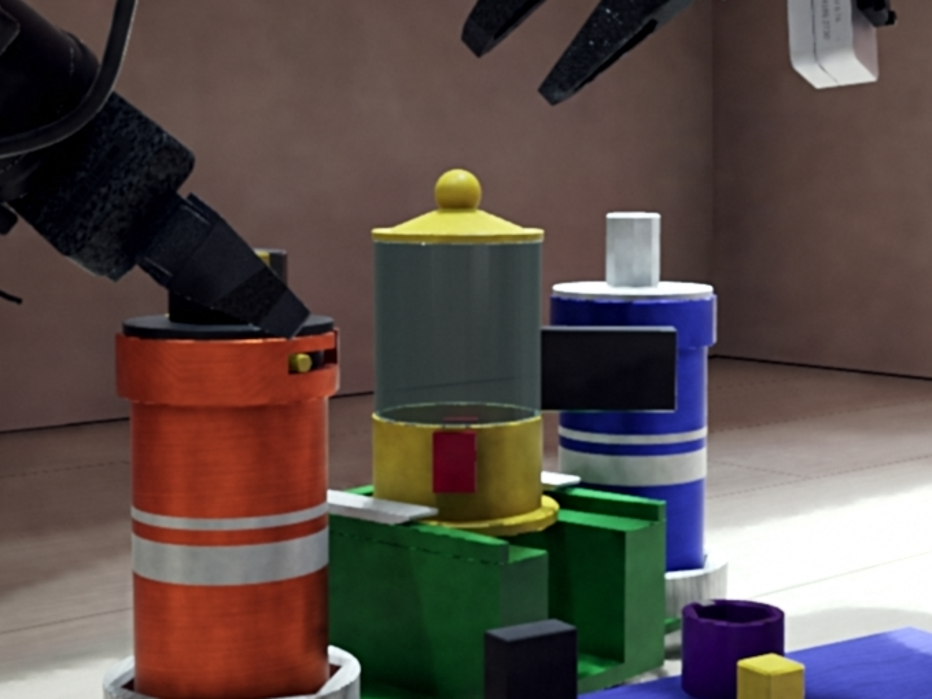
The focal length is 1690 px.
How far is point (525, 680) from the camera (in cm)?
53.0
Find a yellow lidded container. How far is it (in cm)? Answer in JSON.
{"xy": [437, 284], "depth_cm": 69.8}
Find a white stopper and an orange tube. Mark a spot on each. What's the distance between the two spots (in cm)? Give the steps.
White stopper: at (638, 243), depth ≈ 82.1 cm
Orange tube: at (191, 433), depth ≈ 60.2 cm
Gap in the image plane ≈ 18.6 cm
Depth gap = 82.1 − 60.2 = 21.9 cm
Distance = √(gap in the image plane² + depth gap²) = √(18.6² + 21.9²) = 28.7 cm
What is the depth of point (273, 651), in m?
0.614
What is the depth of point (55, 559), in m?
0.953
